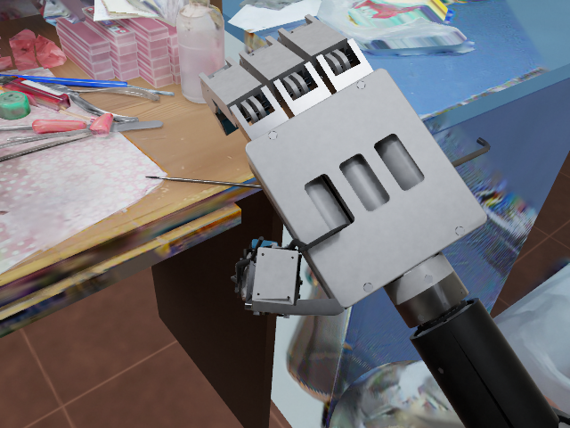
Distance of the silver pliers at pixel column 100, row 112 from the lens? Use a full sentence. Measured from the camera, the silver pliers at pixel column 100, row 112 is 54 cm away.
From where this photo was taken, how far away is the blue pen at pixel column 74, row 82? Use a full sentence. Seen from the camera, the blue pen at pixel column 74, row 82 lies at a depth of 58 cm.
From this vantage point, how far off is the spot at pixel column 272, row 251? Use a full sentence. The camera is separated from the spot at pixel column 272, row 251 by 30 cm.
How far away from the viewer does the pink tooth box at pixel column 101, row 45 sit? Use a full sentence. The camera is separated from the pink tooth box at pixel column 101, row 45 by 58 cm.
